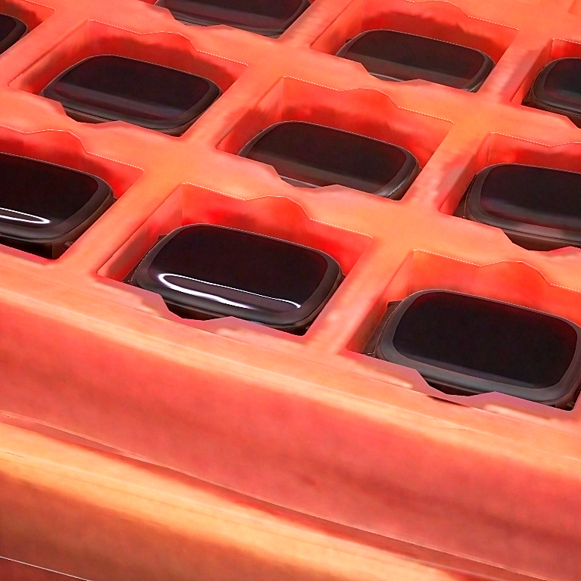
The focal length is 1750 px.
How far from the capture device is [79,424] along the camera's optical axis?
0.434 m

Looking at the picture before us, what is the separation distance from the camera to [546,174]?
50.8 centimetres

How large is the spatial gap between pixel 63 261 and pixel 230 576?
8.8cm

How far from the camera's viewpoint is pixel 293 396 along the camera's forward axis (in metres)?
0.404

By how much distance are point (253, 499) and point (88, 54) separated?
0.629ft

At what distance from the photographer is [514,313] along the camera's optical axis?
438mm

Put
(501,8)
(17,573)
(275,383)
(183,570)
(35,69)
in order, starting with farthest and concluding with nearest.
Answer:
(501,8)
(35,69)
(17,573)
(183,570)
(275,383)

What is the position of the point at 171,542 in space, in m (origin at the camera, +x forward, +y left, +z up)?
(0.429, 0.029, -0.062)

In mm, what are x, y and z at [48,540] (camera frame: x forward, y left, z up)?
(441, 61, -63)

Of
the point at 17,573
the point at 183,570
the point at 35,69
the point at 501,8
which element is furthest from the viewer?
the point at 501,8

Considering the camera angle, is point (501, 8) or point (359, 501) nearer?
point (359, 501)

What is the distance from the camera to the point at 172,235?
1.514 feet

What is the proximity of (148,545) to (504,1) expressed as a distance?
0.256 m

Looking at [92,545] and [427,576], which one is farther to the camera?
[92,545]

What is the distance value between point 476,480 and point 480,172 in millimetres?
136

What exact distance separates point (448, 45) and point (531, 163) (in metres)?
0.076

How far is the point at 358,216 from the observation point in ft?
1.542

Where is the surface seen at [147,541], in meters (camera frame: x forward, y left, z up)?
(0.431, 0.035, -0.062)

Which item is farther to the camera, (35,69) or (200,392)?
(35,69)

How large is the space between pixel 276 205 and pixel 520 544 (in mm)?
124

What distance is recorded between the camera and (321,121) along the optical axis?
539 millimetres

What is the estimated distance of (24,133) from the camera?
0.488 m

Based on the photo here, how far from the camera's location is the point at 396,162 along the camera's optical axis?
0.507 meters
